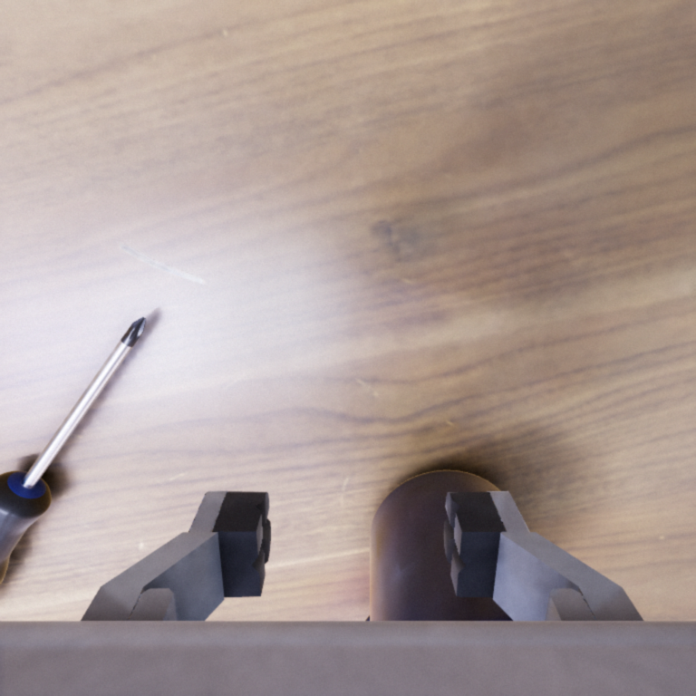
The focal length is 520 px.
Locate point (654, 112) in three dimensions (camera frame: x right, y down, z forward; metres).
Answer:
(0.124, -0.095, 0.212)

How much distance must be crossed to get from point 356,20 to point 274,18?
1.25 inches

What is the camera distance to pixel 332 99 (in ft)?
0.69

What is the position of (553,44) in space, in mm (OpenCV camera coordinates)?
(80, -119, 205)

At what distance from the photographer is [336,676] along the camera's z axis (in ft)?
0.23

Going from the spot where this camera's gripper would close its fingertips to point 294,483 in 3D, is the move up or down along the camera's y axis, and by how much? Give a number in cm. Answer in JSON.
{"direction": "down", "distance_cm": 2.7}

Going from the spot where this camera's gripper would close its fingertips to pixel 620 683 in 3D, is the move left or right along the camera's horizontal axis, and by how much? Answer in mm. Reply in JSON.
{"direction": "right", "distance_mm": 33}

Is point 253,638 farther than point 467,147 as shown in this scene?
No

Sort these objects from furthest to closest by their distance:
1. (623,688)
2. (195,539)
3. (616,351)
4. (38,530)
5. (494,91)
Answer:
(38,530)
(616,351)
(494,91)
(195,539)
(623,688)

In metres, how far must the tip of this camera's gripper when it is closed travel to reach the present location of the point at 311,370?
0.12

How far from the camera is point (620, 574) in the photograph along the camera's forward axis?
28.1 cm

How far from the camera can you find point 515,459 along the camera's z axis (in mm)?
260

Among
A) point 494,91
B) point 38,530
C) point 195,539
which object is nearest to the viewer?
point 195,539

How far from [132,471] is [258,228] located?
137 millimetres

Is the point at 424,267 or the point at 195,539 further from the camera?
the point at 424,267

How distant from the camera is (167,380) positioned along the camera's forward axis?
24.6cm

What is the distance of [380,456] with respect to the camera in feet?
0.85

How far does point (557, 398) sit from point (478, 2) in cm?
17.2

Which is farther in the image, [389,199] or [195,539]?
[389,199]

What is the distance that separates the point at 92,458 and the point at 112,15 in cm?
19.4

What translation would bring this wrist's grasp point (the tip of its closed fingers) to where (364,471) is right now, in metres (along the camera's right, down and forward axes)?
(0.006, 0.021, 0.130)

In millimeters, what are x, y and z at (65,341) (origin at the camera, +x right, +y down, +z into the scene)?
(-130, -3, 240)

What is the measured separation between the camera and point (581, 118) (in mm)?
213

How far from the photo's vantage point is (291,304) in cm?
23.6

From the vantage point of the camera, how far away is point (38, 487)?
24.9 cm

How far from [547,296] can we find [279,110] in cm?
14.0

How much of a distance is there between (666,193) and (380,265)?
0.408 ft
